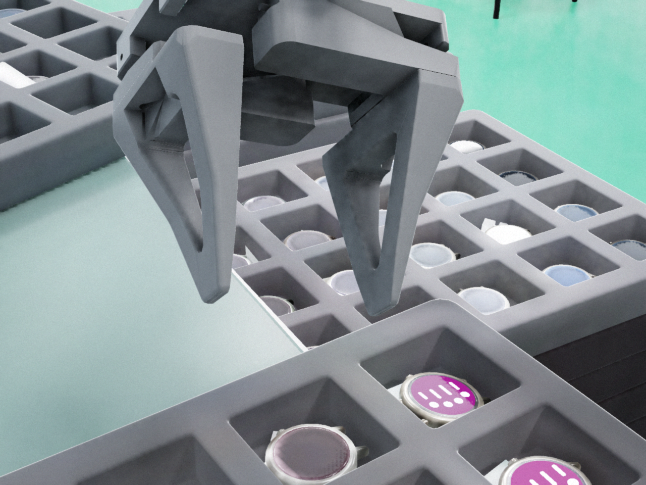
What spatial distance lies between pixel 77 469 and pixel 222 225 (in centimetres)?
17.1

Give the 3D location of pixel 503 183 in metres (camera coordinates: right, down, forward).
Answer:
(0.153, -0.050, 0.877)

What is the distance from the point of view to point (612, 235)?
2.737 feet

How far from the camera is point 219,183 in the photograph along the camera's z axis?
31.0 centimetres

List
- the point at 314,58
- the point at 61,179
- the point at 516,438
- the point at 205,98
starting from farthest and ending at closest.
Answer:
the point at 61,179 → the point at 516,438 → the point at 314,58 → the point at 205,98

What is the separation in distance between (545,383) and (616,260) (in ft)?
1.058

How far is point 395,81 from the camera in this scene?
0.353m

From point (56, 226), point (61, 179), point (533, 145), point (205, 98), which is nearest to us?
point (205, 98)

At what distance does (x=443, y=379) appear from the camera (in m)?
0.501

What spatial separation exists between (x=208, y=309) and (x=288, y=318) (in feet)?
0.428

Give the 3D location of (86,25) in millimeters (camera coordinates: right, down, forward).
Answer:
(-204, -187, 896)

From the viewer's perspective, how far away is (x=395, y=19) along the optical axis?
0.351m

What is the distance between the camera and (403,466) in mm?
433

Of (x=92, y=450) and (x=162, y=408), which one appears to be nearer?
(x=92, y=450)

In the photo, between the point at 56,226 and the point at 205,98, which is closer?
the point at 205,98

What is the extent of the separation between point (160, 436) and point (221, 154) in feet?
0.591

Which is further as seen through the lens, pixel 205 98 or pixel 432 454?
pixel 432 454

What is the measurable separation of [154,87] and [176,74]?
0.023m

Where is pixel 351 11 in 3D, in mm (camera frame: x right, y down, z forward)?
(9, -76, 343)

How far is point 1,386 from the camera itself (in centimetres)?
53.0

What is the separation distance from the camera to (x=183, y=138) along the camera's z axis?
1.136 feet

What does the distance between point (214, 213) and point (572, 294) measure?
478mm

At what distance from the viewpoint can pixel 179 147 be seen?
0.350 metres
